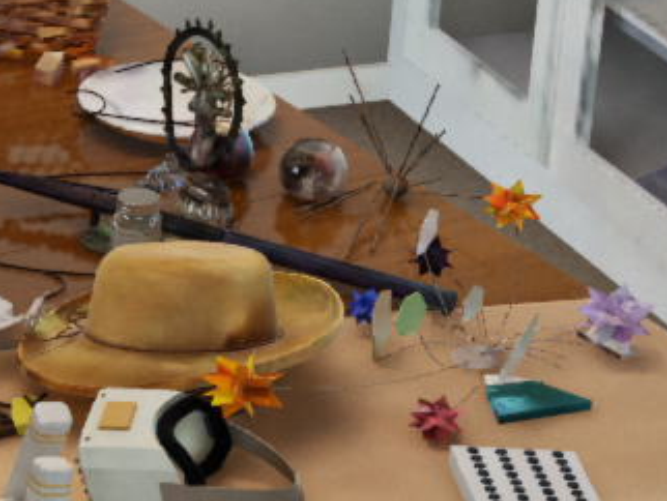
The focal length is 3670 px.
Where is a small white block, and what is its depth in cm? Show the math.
Pixel: (547, 483)
Edges: (457, 488), (596, 494)
Apparent size = √((596 − 457)² + (494 − 488)²) = 139 px
True size ≈ 12.4 cm
Distance = focal length × true size ÷ apparent size = 3670 × 12.4 ÷ 139 = 327.4 cm
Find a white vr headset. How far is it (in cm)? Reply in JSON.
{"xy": [119, 456], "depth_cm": 321.0}
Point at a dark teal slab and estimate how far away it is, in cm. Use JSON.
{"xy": [533, 398], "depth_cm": 349.5}
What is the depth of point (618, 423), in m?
3.48
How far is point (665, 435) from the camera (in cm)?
345.8
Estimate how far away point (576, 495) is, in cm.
329.2
